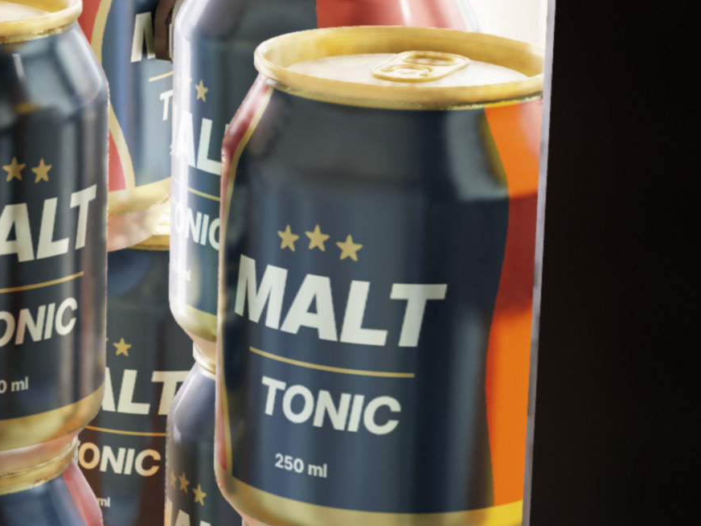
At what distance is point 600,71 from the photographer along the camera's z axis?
43.0cm

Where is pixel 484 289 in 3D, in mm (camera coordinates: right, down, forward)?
(23, 4, 556)

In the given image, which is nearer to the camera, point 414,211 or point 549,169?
point 549,169

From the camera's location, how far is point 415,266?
55.2cm

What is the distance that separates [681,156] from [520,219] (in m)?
0.13

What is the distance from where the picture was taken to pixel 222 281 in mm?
578

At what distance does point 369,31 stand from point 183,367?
0.21 meters

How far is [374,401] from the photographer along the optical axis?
558 millimetres

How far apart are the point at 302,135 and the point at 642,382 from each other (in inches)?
5.25

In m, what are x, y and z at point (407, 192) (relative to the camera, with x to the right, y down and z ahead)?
(0.010, -0.012, 0.549)

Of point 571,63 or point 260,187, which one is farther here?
point 260,187

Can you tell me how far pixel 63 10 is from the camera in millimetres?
604

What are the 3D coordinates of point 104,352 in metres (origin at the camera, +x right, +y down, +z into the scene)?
(-0.048, 0.017, 0.630)

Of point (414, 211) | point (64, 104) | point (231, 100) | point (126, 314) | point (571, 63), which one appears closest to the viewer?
point (571, 63)

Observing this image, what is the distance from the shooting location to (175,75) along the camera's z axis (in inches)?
26.87

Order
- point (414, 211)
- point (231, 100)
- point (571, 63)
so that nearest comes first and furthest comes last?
point (571, 63)
point (414, 211)
point (231, 100)

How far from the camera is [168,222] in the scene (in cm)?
81.4

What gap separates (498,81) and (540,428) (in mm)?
141

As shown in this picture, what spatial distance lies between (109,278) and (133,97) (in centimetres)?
5.6

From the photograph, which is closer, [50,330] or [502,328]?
[502,328]

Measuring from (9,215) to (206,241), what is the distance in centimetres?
8.7

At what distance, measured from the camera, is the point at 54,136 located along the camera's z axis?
0.60 m

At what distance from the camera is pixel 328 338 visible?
55.8cm
